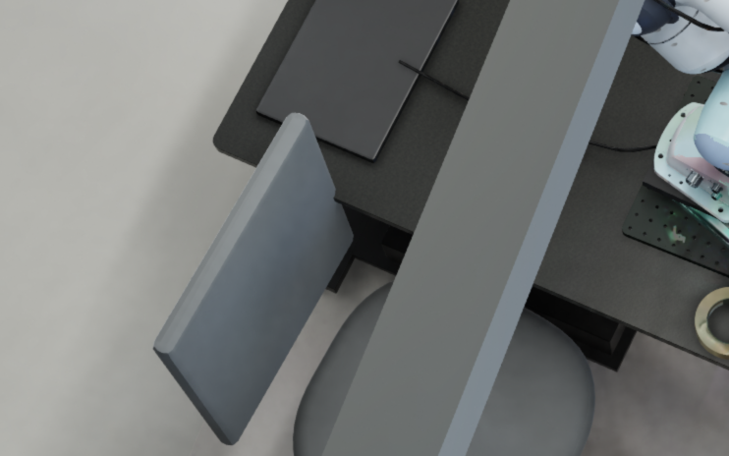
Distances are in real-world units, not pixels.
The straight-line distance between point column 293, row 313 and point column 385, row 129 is 1 foot.
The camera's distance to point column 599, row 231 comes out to 12 feet.
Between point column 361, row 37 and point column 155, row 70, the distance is 3 feet.
